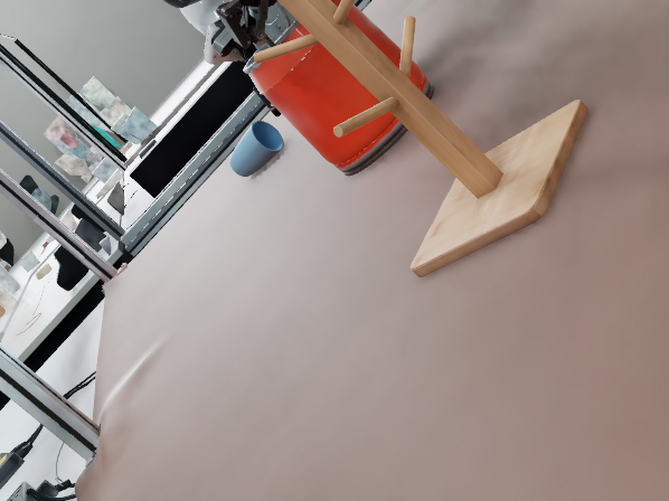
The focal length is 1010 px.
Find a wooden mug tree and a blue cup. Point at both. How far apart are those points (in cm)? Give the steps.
Wooden mug tree: pixel (529, 162), depth ≈ 90.8 cm
Blue cup: pixel (265, 148), depth ≈ 202.3 cm
Gap in the image plane ≈ 25.4 cm
Depth gap = 202.3 - 90.8 = 111.5 cm
Distance = √(gap in the image plane² + depth gap²) = √(25.4² + 111.5²) = 114.4 cm
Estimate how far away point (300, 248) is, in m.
1.382
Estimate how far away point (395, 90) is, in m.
0.902
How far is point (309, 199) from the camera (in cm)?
154.9
